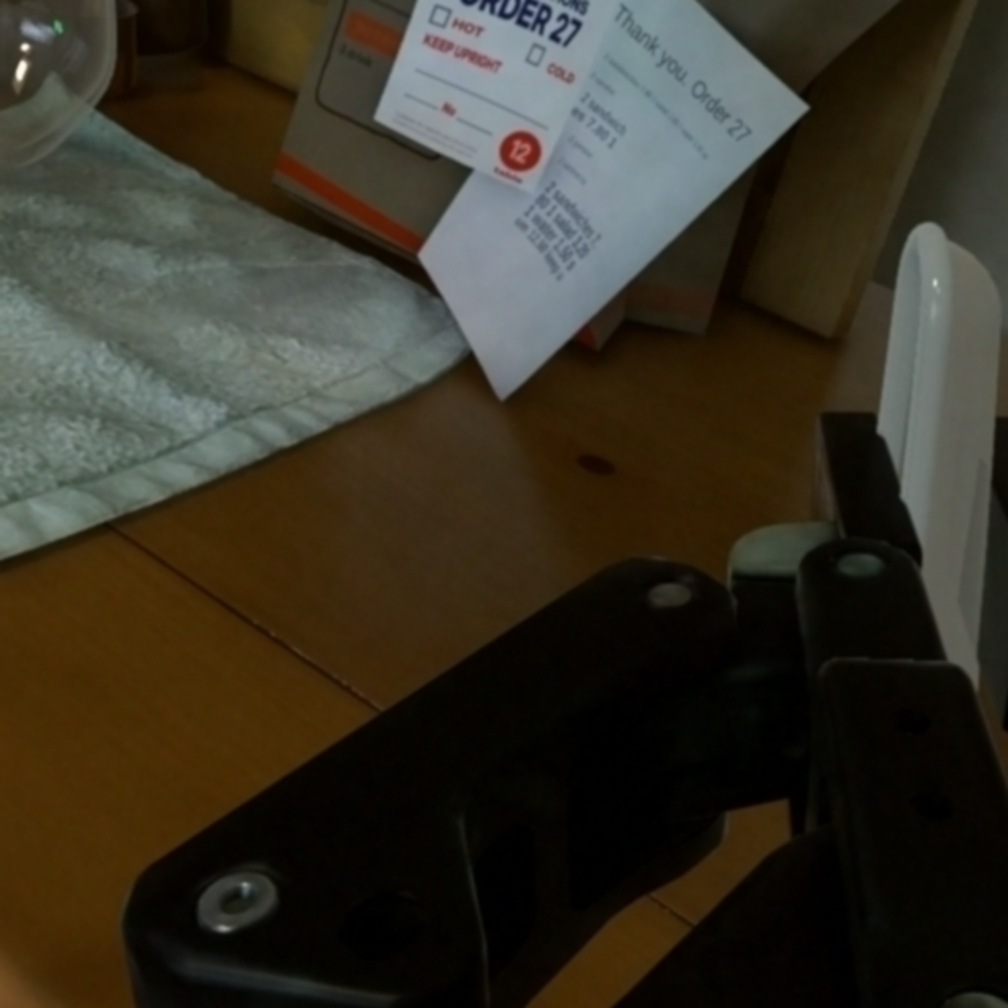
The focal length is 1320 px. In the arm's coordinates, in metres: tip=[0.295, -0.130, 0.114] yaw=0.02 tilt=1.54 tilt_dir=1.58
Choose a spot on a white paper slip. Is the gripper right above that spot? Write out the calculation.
White paper slip: at (630, 156)
Going straight down, the gripper lands: below the image
Offset right in the image: about -0.042 m
Offset up in the image: about 0.250 m
Image right, in the arm's axes = (cos(yaw), sin(yaw)) = (cos(0.02), sin(0.02)) = (1.000, 0.020)
Image up, in the arm's axes = (-sin(yaw), cos(yaw)) = (-0.020, 1.000)
Move = offset right * image right + offset up * image up = -0.042 * (1.000, 0.020) + 0.250 * (-0.020, 1.000) = (-0.047, 0.249) m
New position = tip + move = (0.295, -0.130) + (-0.047, 0.249) = (0.248, 0.119) m
Distance to move = sqrt((-0.047)^2 + 0.249^2) = 0.253 m
Lined up (within 0.02 m)? 0.253 >= 0.02, so no
